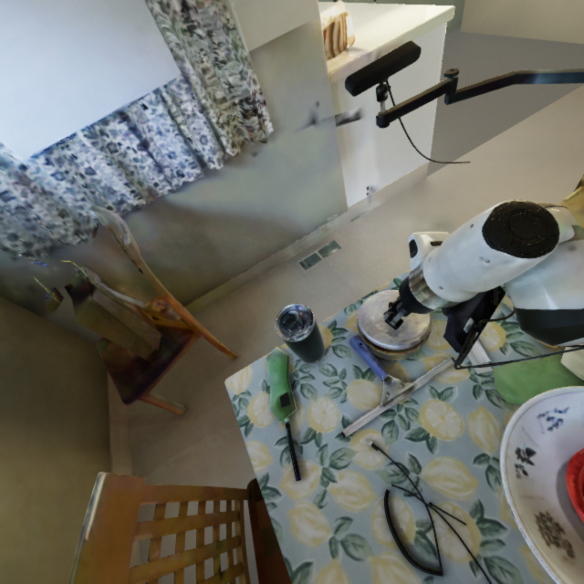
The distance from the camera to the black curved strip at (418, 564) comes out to 46.3 centimeters.
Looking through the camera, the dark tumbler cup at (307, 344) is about 61.4 centimeters away.
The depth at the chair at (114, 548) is 47.3 centimeters.
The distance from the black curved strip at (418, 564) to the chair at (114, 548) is 50.5 centimeters.
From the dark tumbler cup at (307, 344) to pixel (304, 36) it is 130.8 centimeters.
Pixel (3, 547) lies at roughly 85.0 centimeters from the camera.
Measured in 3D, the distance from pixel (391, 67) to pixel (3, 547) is 167.6 centimeters.
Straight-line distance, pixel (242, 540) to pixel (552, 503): 70.8 centimeters.
